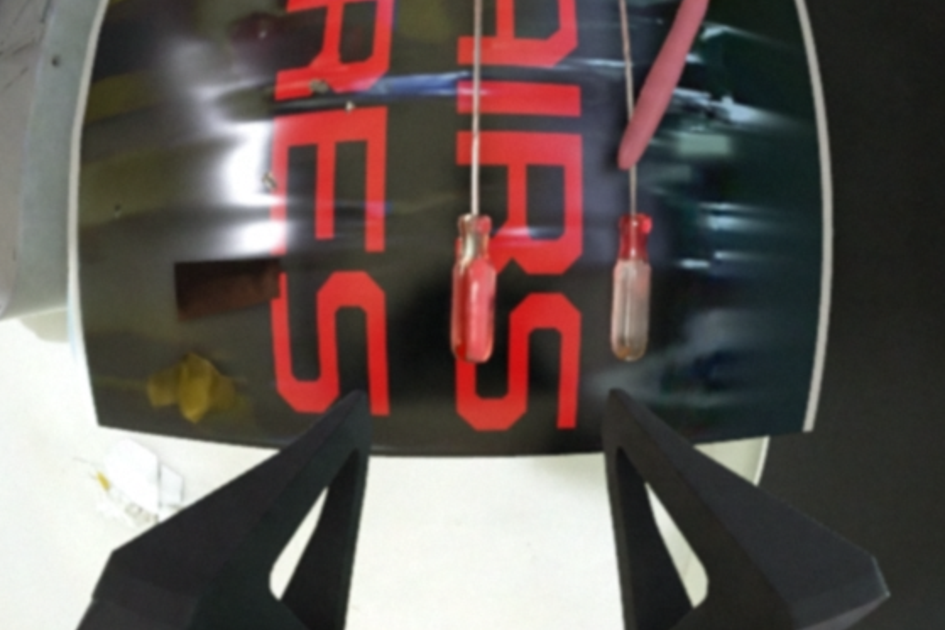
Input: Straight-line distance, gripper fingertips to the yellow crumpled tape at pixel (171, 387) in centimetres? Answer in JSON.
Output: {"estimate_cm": 16.3}
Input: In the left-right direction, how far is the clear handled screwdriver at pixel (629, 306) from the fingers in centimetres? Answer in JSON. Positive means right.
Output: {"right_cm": 5.5}
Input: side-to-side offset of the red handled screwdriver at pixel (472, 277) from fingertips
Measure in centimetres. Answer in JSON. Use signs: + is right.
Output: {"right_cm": -0.5}
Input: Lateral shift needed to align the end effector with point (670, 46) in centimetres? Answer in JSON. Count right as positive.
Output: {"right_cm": 7.3}
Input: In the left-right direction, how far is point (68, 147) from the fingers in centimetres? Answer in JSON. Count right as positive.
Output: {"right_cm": -27.0}
